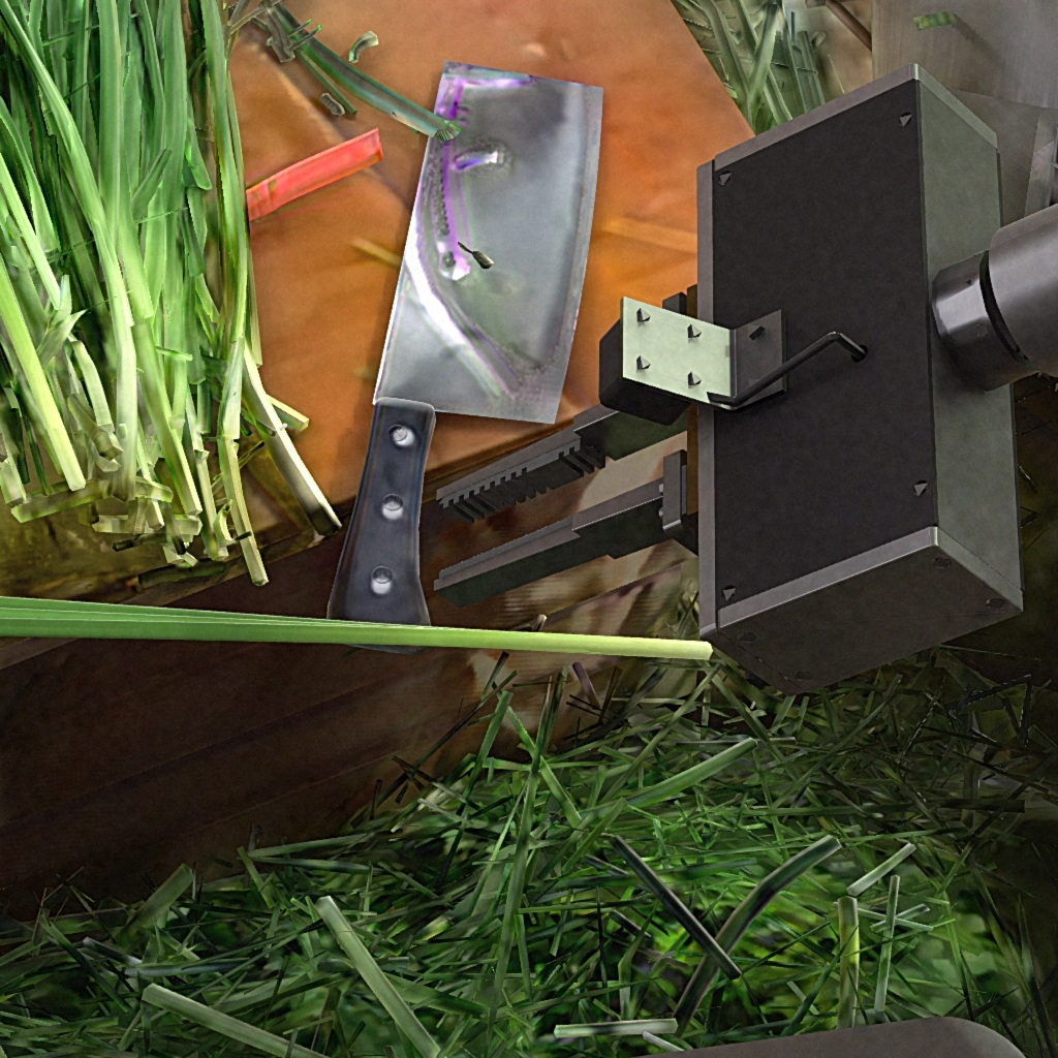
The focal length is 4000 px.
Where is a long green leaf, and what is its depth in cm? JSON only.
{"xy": [119, 617], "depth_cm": 122.7}
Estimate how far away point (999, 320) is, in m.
1.091
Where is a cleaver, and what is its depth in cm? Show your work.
Pixel: (500, 339)
Edges: (386, 336), (565, 375)
Size in the image = sqrt((565 - 386)^2 + (375 - 336)^2) = 183 px
Actual size: about 6.7 cm
Depth = focal length * actual size / size in the image = 4000 * 6.7 / 183 = 146.4 cm
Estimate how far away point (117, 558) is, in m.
1.413
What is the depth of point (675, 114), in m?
1.525
